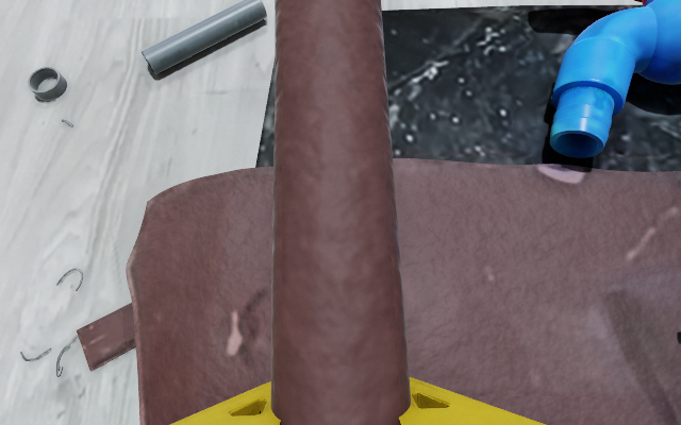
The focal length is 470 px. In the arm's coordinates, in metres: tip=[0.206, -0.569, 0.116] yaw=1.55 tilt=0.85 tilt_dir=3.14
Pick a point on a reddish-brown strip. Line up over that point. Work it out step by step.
Reddish-brown strip: pixel (95, 344)
Where the gripper would land: (343, 403)
Offset right in the picture ≈ -0.217 m
Offset up in the picture ≈ 0.059 m
Picture right, in the arm's axes = (cos(yaw), sin(yaw)) = (cos(1.55), sin(1.55)) = (0.021, 1.000)
Picture up, in the arm's axes = (-sin(yaw), cos(yaw)) = (-1.000, 0.021)
Move = offset right × picture right + offset up × picture up = -0.217 × (0.021, 1.000) + 0.059 × (-1.000, 0.021) = (-0.064, -0.216) m
Target = tip + move = (0.206, -0.569) + (-0.064, -0.216) = (0.142, -0.785) m
Distance to move = √((-0.064)² + (-0.216)²) = 0.225 m
Lined up already (within 0.02 m)? 0.225 ≥ 0.02, so no
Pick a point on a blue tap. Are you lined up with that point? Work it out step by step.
Blue tap: pixel (626, 36)
Where the gripper would land: (343, 403)
Offset right in the picture ≈ 0.091 m
Offset up in the picture ≈ 0.100 m
Picture right, in the arm's axes = (cos(yaw), sin(yaw)) = (cos(1.55), sin(1.55)) = (0.021, 1.000)
Picture up, in the arm's axes = (-sin(yaw), cos(yaw)) = (-1.000, 0.021)
Move = offset right × picture right + offset up × picture up = 0.091 × (0.021, 1.000) + 0.100 × (-1.000, 0.021) = (-0.098, 0.093) m
Target = tip + move = (0.206, -0.569) + (-0.098, 0.093) = (0.108, -0.476) m
Distance to move = √((-0.098)² + 0.093²) = 0.135 m
Lined up (within 0.02 m)? 0.135 ≥ 0.02, so no
